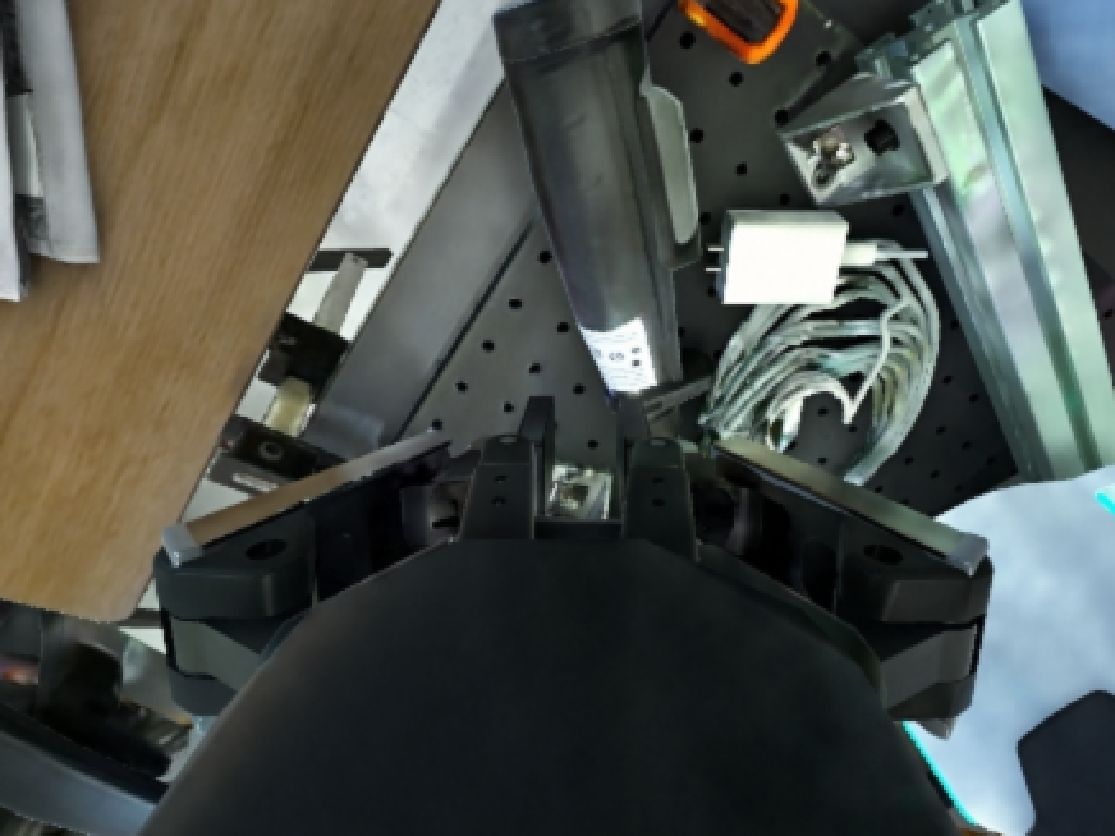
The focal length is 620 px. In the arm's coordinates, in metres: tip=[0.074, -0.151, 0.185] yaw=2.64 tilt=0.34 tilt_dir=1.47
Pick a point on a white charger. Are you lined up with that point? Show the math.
White charger: pixel (788, 256)
Spot straight below the gripper: (558, 294)
Offset right in the image ~ 0.095 m
Offset up in the image ~ 0.022 m
Image right, in the arm's axes = (cos(yaw), sin(yaw)) = (cos(2.64), sin(2.64)) = (-0.877, 0.481)
Image up, in the arm's axes = (-sin(yaw), cos(yaw)) = (-0.481, -0.877)
Move = offset right * image right + offset up * image up = 0.095 * (-0.877, 0.481) + 0.022 * (-0.481, -0.877) = (-0.094, 0.026) m
Goal = tip + move = (0.074, -0.151) + (-0.094, 0.026) = (-0.020, -0.125) m
Length of the move = sqrt((-0.094)**2 + 0.026**2) = 0.098 m
Lined up (within 0.02 m)? 0.098 >= 0.02, so no
